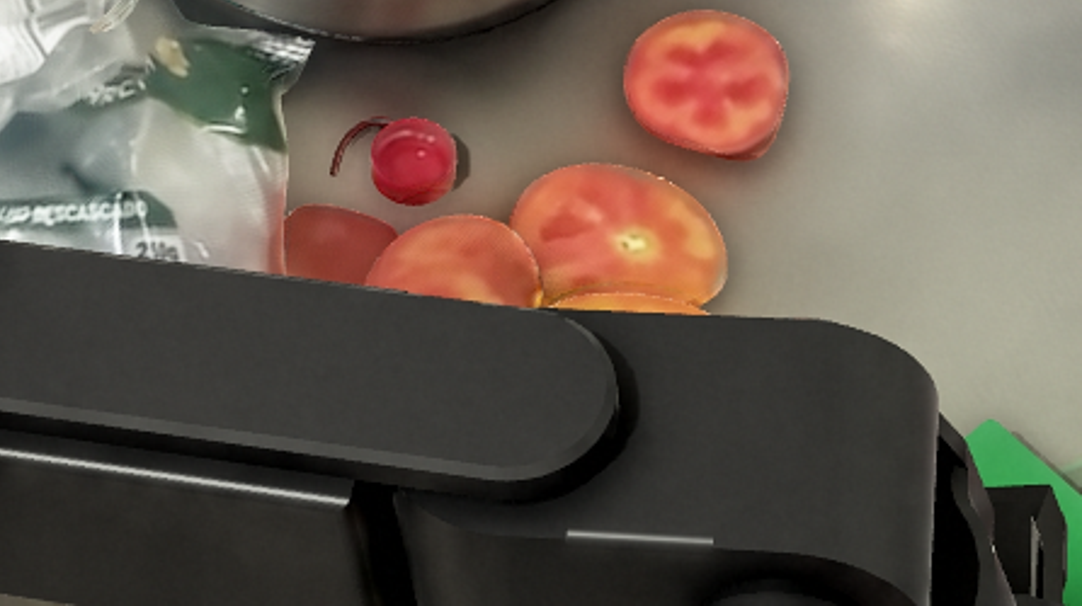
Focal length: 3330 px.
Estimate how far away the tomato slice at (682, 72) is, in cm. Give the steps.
Physical size ≈ 5.7 cm
Opposite edges: (626, 56), (785, 103)
Size in the image = √((785 − 626)² + (103 − 56)²) = 166 px
Distance = focal length × physical size / size in the image = 3330 × 5.7 / 166 = 114.3 cm
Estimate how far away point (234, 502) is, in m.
0.69
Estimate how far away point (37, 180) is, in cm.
106.5
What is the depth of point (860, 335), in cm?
69.5
